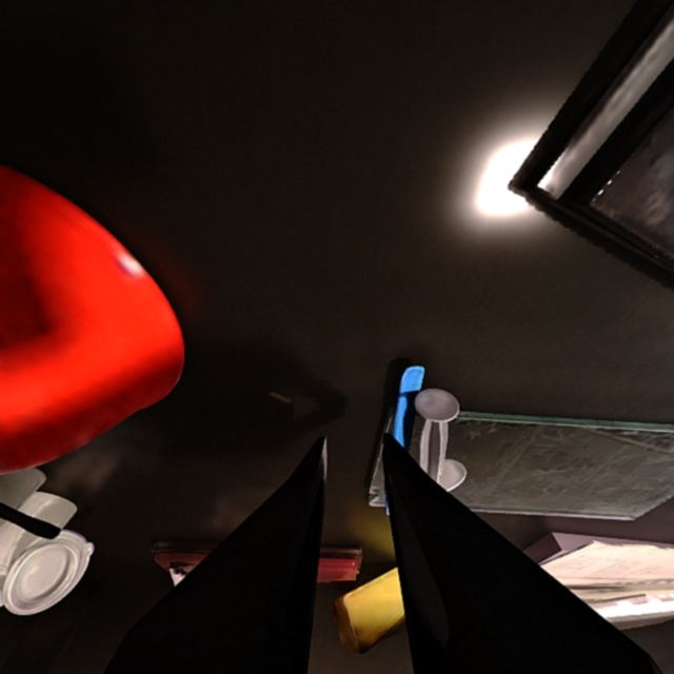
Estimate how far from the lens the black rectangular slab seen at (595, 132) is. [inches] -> Its depth is about 2.4 inches.
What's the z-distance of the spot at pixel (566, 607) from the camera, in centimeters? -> It's 3.5 centimeters away.
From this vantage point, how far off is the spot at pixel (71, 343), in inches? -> Close to 2.8 inches.
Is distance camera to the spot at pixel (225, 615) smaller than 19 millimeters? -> nope
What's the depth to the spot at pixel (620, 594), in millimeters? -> Around 217 millimeters.
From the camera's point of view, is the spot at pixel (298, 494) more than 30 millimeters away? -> yep
